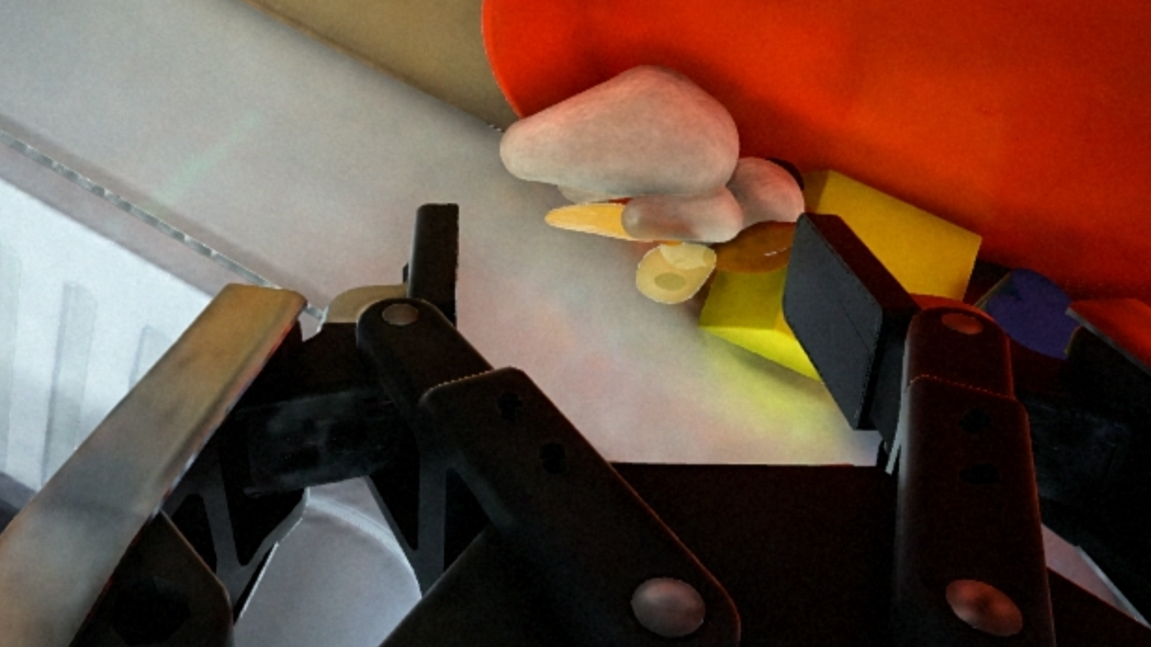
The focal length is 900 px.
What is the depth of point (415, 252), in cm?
14.3
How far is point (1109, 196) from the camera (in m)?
0.176
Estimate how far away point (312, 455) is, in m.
0.116
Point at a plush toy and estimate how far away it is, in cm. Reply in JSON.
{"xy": [594, 135], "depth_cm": 18.7}
